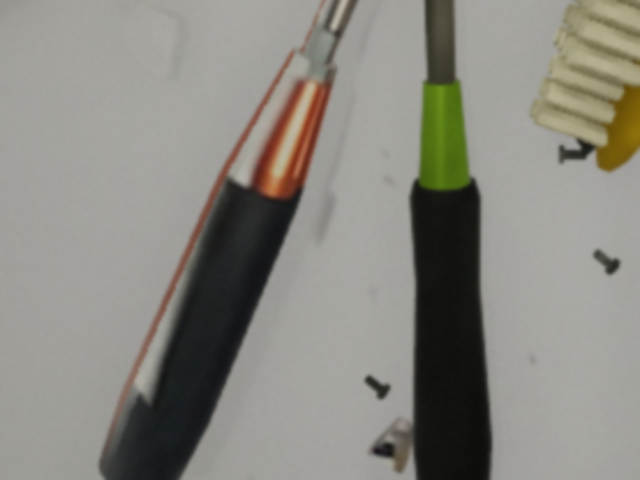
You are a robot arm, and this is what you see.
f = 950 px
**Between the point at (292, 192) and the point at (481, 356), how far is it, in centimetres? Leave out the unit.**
3.3

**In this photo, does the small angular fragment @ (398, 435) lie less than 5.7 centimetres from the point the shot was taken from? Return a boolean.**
False

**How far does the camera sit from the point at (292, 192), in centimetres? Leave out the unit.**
11.8

